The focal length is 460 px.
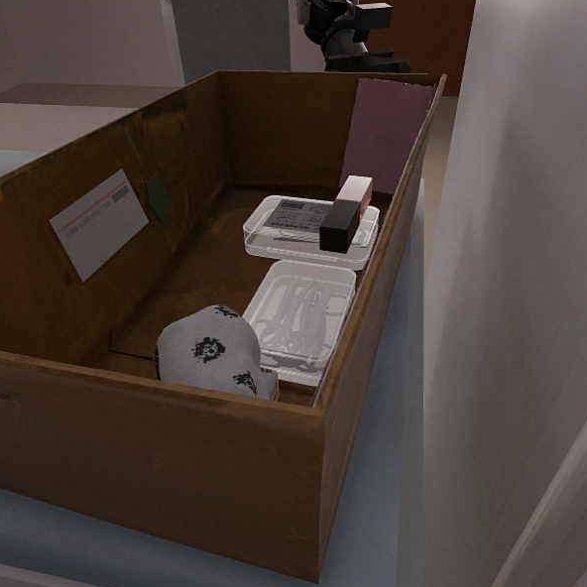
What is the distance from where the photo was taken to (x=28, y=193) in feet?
0.704

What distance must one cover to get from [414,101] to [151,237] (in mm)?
211

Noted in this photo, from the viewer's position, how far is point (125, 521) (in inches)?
7.02

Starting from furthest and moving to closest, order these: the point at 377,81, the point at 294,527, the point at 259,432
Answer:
the point at 377,81, the point at 294,527, the point at 259,432

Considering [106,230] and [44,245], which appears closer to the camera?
[44,245]

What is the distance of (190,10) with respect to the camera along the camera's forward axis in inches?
24.55

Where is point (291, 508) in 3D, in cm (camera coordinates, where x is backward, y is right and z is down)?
(-13.1, -0.1, 6.1)

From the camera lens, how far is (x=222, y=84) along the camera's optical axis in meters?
0.387

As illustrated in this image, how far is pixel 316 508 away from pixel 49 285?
168 mm

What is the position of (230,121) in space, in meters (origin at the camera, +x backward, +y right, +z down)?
(-0.397, -0.054, -0.147)

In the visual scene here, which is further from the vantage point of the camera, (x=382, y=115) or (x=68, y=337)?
(x=382, y=115)

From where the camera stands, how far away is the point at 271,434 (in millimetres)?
102

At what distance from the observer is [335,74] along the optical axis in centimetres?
35.8

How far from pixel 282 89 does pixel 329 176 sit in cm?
7.8

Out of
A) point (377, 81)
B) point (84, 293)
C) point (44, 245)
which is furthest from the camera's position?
point (377, 81)

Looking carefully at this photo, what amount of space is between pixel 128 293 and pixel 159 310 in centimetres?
2.1

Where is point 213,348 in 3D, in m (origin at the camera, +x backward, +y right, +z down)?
(-0.187, -0.032, 0.022)

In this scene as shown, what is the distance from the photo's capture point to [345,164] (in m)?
0.380

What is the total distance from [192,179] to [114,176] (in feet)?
0.293

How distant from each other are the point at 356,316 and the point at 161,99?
10.25 inches

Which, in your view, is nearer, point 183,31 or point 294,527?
point 294,527

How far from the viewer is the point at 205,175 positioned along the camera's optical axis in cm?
36.8

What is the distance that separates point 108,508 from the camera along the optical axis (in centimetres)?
17.4
